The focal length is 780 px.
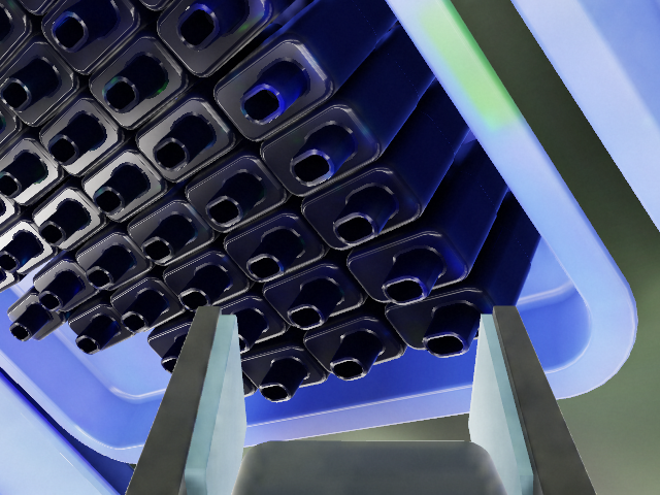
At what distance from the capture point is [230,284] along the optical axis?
30.8 centimetres

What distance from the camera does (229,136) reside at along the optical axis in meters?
0.259

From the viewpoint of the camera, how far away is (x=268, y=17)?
223 mm

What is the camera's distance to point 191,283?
30.2cm

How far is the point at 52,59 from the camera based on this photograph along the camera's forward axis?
27.3 centimetres

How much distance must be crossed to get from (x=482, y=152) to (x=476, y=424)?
0.488ft

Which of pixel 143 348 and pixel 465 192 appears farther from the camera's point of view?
pixel 143 348

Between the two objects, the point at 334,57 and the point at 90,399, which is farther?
the point at 90,399

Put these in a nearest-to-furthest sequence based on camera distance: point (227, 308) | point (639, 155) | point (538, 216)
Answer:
point (639, 155) → point (538, 216) → point (227, 308)

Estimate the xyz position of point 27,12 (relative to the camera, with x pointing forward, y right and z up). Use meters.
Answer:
(0.266, -0.102, 0.079)

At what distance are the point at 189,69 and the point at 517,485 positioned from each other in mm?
178

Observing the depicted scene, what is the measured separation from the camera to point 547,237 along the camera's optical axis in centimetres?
25.7

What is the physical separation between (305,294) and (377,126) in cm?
7.3

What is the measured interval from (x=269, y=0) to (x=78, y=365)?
367 millimetres

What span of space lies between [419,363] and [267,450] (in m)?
0.284

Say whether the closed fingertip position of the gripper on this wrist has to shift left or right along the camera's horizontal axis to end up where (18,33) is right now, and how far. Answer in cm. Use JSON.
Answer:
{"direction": "left", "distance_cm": 11.2}

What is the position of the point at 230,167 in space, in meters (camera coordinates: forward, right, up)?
(0.268, -0.034, 0.027)

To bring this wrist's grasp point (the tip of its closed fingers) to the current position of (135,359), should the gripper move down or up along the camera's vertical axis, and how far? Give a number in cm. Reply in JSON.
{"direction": "down", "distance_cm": 4.6}

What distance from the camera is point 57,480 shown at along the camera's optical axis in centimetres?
69.0

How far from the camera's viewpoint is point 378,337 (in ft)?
0.948

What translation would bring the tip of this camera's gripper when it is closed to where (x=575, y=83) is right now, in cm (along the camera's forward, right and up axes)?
(6.7, 6.4, 7.0)

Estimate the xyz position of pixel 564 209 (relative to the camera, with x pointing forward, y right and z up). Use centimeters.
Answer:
(24.8, 7.5, 1.2)

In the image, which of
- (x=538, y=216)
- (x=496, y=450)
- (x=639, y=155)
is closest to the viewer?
(x=496, y=450)

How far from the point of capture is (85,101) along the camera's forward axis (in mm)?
279

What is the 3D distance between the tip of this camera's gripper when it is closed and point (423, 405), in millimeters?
199

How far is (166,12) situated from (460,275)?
4.82 inches

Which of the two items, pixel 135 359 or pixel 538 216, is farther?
pixel 135 359
